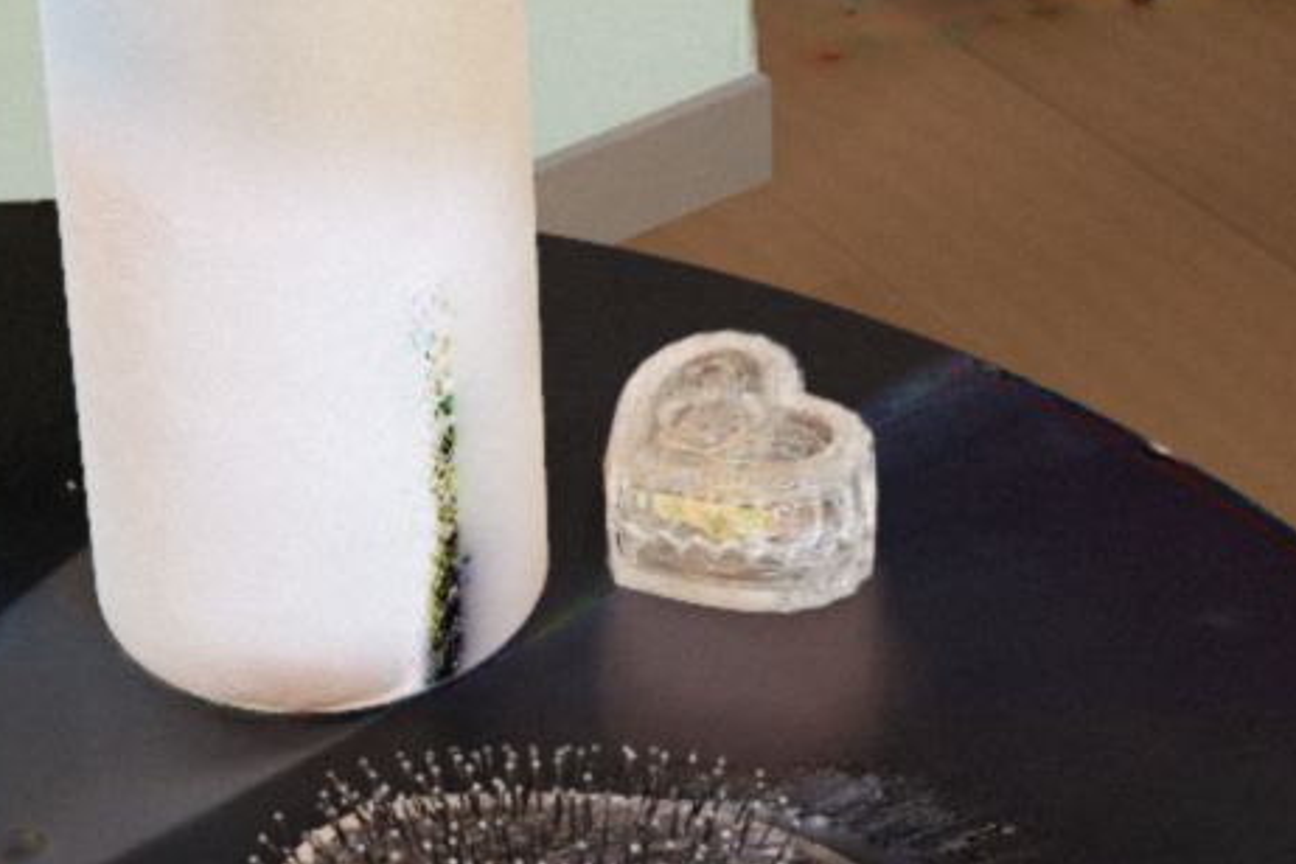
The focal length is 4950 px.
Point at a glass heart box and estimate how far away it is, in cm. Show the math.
Pixel: (657, 551)
Endpoints: (609, 561), (875, 555)
Size in the image = √((875 − 609)² + (561 − 555)²) = 266 px
True size ≈ 7.2 cm
Distance = focal length × true size / size in the image = 4950 × 7.2 / 266 = 134.0 cm
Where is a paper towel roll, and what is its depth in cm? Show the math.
Pixel: (329, 203)
Endpoints: (61, 232), (535, 207)
Size in the image = √((535 − 61)² + (232 − 207)²) = 475 px
True size ≈ 12.3 cm
Distance = focal length × true size / size in the image = 4950 × 12.3 / 475 = 128.2 cm
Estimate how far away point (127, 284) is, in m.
1.27
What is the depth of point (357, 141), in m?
1.23
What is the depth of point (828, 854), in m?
1.24
